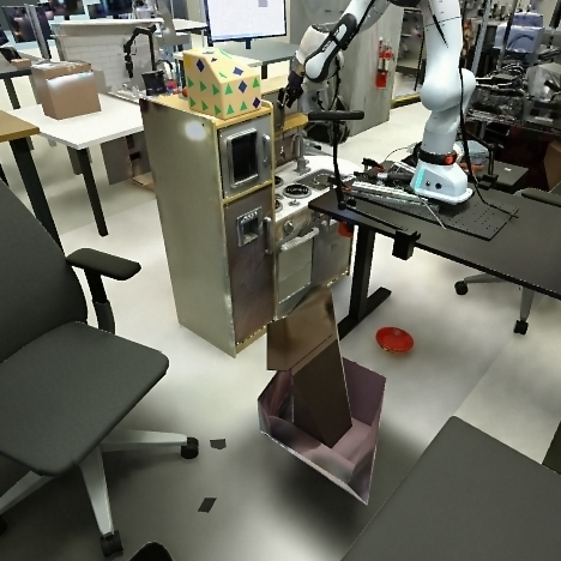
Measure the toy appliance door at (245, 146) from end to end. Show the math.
Real span ~ 23.8 cm
Opposite edges: (243, 121), (249, 189)
Apparent span = sqrt((249 - 243)**2 + (189 - 121)**2) = 68 px
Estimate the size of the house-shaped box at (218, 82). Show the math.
Real span ~ 24.6 cm
Opposite edges: (185, 87), (259, 78)
Apparent span = sqrt((259 - 185)**2 + (87 - 78)**2) = 75 px
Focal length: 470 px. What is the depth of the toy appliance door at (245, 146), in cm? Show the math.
Depth = focal length * real span / apparent span = 470 * 23.8 / 68 = 164.5 cm
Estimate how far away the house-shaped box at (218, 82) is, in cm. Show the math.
Depth = focal length * real span / apparent span = 470 * 24.6 / 75 = 154.2 cm
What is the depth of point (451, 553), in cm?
122.4
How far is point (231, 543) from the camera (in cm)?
146.4
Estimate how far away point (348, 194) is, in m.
1.814
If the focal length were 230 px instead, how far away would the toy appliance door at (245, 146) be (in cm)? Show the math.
Depth = focal length * real span / apparent span = 230 * 23.8 / 68 = 80.5 cm
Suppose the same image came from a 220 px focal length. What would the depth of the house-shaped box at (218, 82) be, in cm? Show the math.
Depth = focal length * real span / apparent span = 220 * 24.6 / 75 = 72.2 cm
